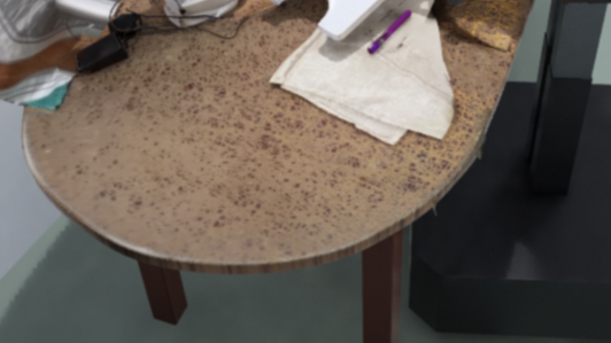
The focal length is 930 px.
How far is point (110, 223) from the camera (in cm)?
138.8
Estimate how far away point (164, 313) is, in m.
2.090
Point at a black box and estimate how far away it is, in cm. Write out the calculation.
Location: (91, 57)
Edge pixels: (78, 65), (122, 43)
Size in pixels = √((122 − 78)² + (65 − 43)²) = 49 px
Real size ≈ 8.9 cm
Depth = focal length × real size ÷ size in pixels = 930 × 8.9 ÷ 49 = 168.9 cm
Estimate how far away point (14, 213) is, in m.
2.186
